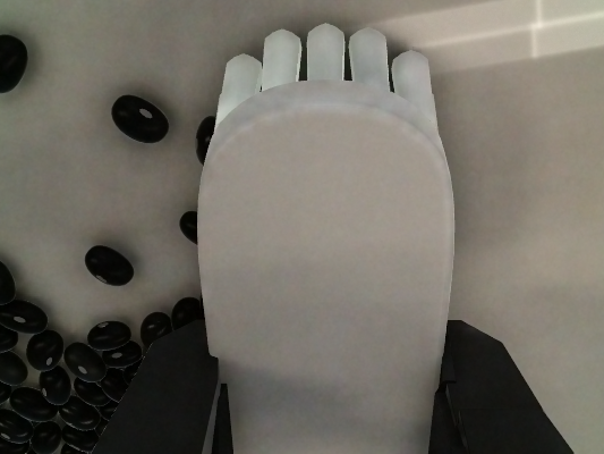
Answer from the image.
Question: Camera distance of the white brush seen at [341, 350] (cm)? A rough figure will do. Number only.
Answer: 12

Question: Along the viewing direction, how far away is the spot at [44, 8] (cm)? A rough figure will do. Number only.
Answer: 12

Question: The spot at [243, 162] — depth (cm)? A rough figure will do. Number only.
Answer: 10

Question: Does the spot at [137, 215] or the spot at [228, 125] sit farther from the camera?
Answer: spot at [137, 215]

Question: How far is the spot at [568, 49] from me, looking through this camera (cm)? A rough figure will do. Number only.
Answer: 12

Question: Depth estimate for the spot at [262, 58], please. Measure in cm. A rough figure will do. Number only.
Answer: 12

Question: How far is the spot at [122, 39] from me, looking through this camera (cm)? A rough figure will do. Number only.
Answer: 12

